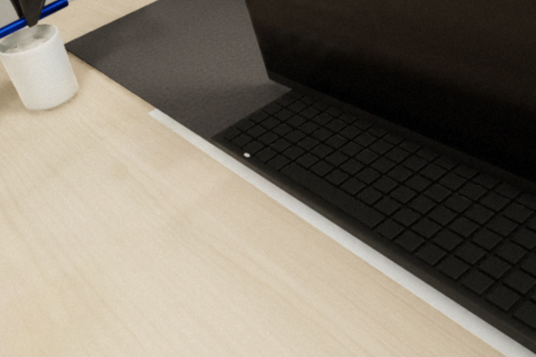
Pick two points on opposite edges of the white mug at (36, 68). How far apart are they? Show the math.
True size: about 8.0 cm
Opposite edges: (12, 81), (67, 54)
Size in pixels = sqrt((67 - 12)^2 + (81 - 54)^2) = 61 px
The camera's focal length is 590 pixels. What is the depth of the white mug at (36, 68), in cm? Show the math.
Distance from the camera = focal length * true size / size in pixels = 590 * 8.0 / 61 = 77.4 cm
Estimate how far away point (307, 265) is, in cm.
47.9
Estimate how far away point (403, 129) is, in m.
0.541
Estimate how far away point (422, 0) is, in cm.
42.5
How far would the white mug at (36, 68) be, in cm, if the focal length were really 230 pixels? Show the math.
Distance from the camera = focal length * true size / size in pixels = 230 * 8.0 / 61 = 30.2 cm
